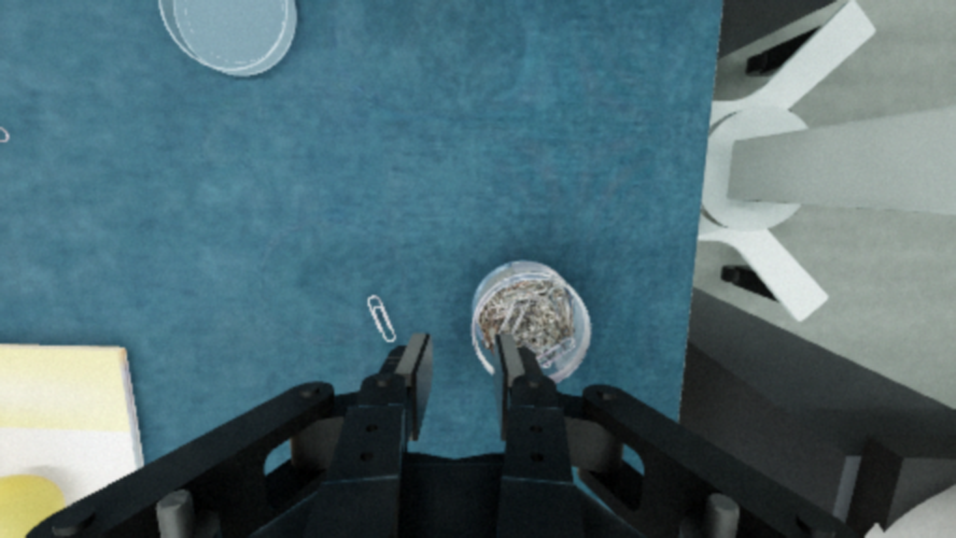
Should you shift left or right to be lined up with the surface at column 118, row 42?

left

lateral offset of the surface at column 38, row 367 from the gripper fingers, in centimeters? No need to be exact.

left by 24 cm

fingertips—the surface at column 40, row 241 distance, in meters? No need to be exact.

0.25 m

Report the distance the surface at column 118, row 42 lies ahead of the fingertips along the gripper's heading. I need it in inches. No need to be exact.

3 in

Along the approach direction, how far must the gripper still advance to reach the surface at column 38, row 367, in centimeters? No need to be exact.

8 cm

